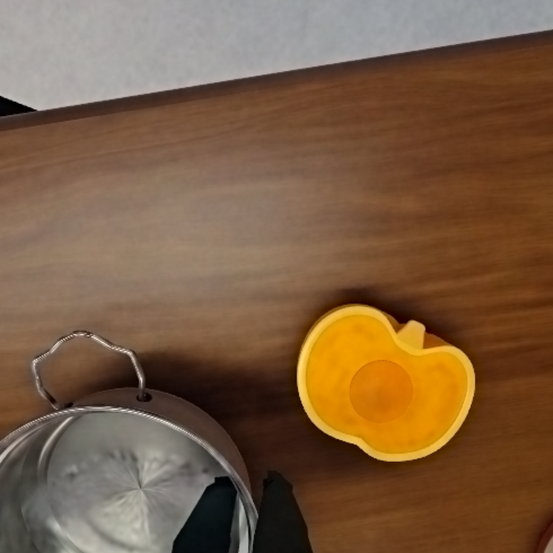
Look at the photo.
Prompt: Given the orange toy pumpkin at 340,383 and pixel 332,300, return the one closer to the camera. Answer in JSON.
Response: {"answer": "orange toy pumpkin at 340,383"}

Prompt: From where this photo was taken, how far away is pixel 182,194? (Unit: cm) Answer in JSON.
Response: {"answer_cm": 15.3}

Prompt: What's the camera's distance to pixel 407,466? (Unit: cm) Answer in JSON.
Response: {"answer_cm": 17.4}

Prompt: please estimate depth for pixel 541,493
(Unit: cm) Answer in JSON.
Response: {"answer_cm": 17.6}

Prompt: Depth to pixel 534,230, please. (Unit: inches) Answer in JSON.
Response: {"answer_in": 6.1}

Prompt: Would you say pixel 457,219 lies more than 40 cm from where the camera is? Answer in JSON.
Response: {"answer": false}

